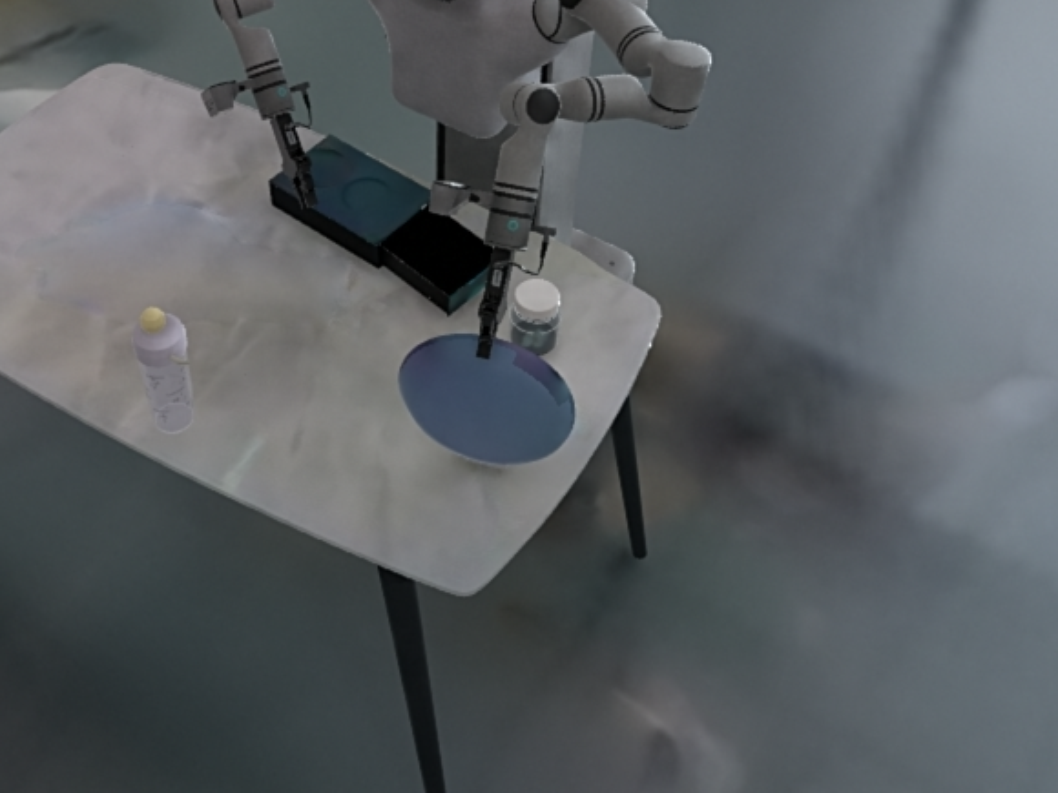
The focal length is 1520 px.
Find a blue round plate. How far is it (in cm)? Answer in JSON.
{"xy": [531, 420], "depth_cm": 202.4}
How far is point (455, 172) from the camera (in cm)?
279.8
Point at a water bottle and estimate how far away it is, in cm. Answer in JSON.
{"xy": [170, 383], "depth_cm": 216.2}
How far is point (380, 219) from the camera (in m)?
2.477
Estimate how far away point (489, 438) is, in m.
2.072
